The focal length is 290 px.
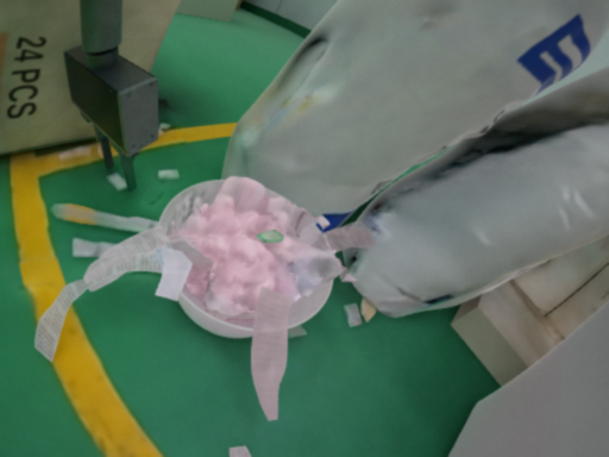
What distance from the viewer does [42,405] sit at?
14.5 centimetres

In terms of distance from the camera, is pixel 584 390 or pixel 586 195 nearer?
pixel 584 390

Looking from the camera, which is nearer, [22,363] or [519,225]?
[22,363]

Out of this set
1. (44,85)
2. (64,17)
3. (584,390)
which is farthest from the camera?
(44,85)

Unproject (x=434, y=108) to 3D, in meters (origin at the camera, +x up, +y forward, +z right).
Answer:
(0.121, 0.253, 0.132)

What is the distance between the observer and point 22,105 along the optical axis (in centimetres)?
24.1

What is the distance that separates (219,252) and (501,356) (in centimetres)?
50.6

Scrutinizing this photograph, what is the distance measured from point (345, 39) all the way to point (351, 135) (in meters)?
0.10

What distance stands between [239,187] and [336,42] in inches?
7.89

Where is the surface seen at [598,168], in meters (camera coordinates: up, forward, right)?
(0.070, 0.202, 0.345)

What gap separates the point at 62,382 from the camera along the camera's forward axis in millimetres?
171

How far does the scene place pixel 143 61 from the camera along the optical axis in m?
0.35

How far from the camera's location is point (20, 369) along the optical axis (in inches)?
5.95

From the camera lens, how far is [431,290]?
1.253 feet

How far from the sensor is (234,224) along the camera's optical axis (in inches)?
10.81

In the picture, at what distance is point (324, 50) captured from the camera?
0.827ft

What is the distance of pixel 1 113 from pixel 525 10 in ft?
2.04
